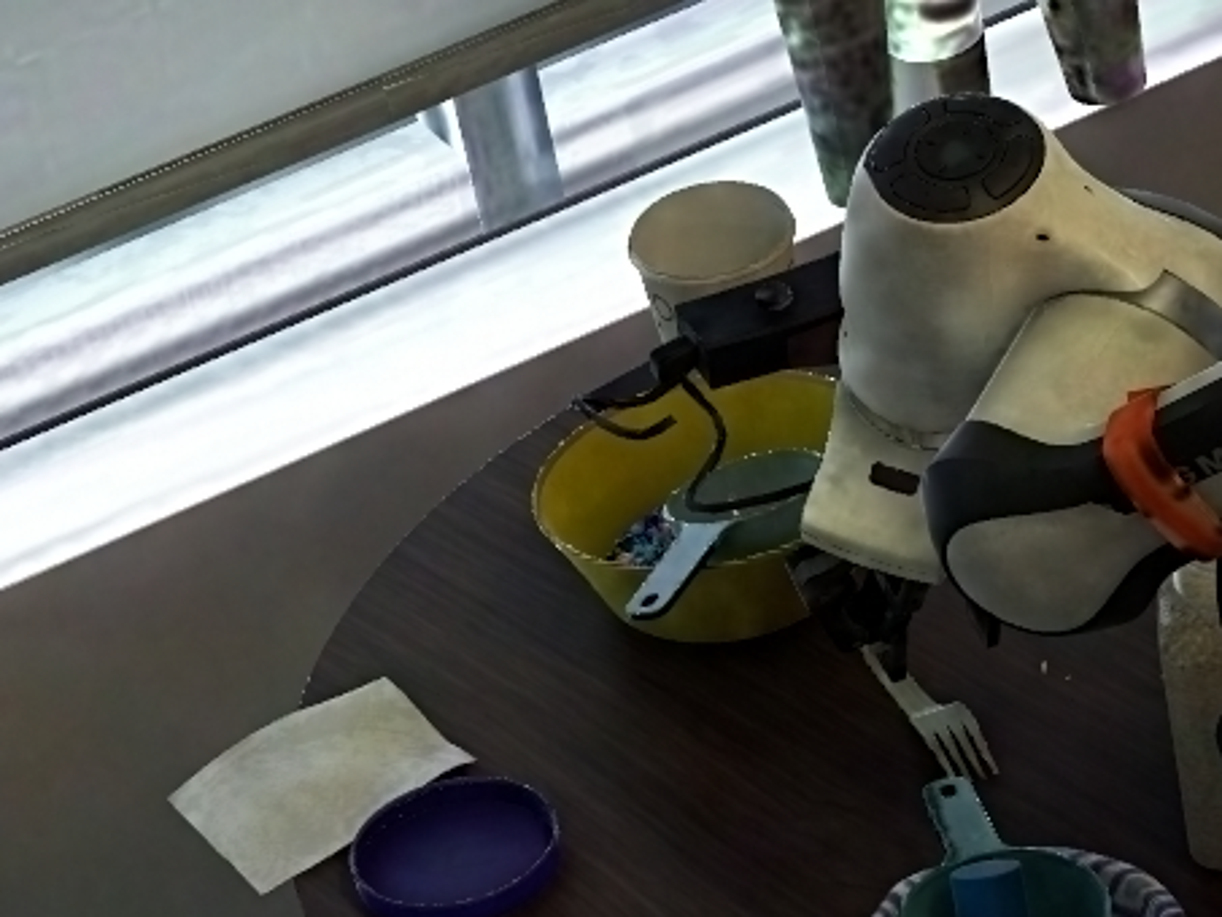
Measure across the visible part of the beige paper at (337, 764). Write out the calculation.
True size ≈ 12.1 cm
Edge pixels: (213, 845), (419, 712)
Size in the image = √((419 - 213)² + (845 - 712)²) = 245 px
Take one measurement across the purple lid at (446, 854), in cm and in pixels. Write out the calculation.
True size ≈ 9.8 cm
Edge pixels: (353, 878), (558, 827)
Size in the image = √((558 - 353)² + (878 - 827)²) = 211 px
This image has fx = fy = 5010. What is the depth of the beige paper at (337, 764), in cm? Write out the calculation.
Distance = focal length × true size / size in the image = 5010 × 12.1 / 245 = 247.4 cm
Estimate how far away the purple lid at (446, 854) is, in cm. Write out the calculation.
Distance = focal length × true size / size in the image = 5010 × 9.8 / 211 = 232.7 cm
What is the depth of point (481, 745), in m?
2.367
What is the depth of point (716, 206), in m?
2.525
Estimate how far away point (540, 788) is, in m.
2.329
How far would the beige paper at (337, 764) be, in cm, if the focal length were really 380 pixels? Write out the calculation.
Distance = focal length × true size / size in the image = 380 × 12.1 / 245 = 18.8 cm
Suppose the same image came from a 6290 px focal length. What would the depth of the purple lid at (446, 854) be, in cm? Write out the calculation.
Distance = focal length × true size / size in the image = 6290 × 9.8 / 211 = 292.1 cm
